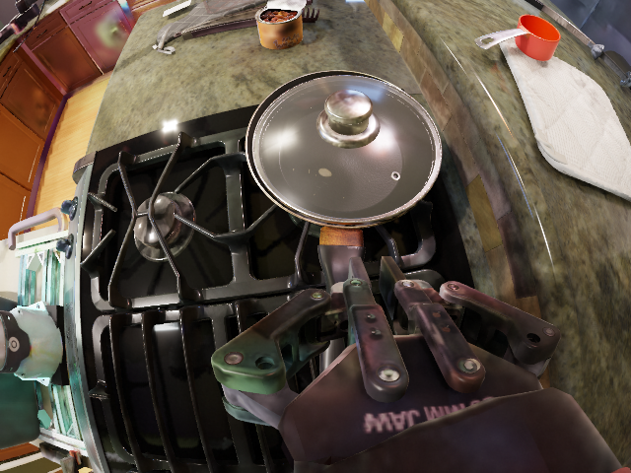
Camera-to-red measuring cup @ [542, 40] range?
a. 180 mm b. 315 mm c. 59 mm d. 103 mm
Answer: a
Camera-to-glass lid @ [335, 148] range?
a. 159 mm b. 244 mm
Answer: b
Camera-to-grate @ [187, 465] range?
a. 234 mm b. 151 mm c. 98 mm
Answer: a
Camera-to-white pot holder @ [569, 138] range?
a. 368 mm b. 179 mm
Answer: b
Camera-to-surface at [179, 246] range?
a. 340 mm b. 83 mm c. 689 mm d. 168 mm
Answer: a
Camera-to-surface at [334, 320] range?
a. 31 mm b. 48 mm c. 75 mm d. 117 mm
Answer: d
Tell me the distance between the camera and the surface at [627, 197].
a. 317 mm b. 165 mm c. 86 mm d. 45 mm
Answer: b
Is the surface at [150, 348] set back farther from the camera than the surface at [594, 345]?
a. Yes b. No
Answer: a
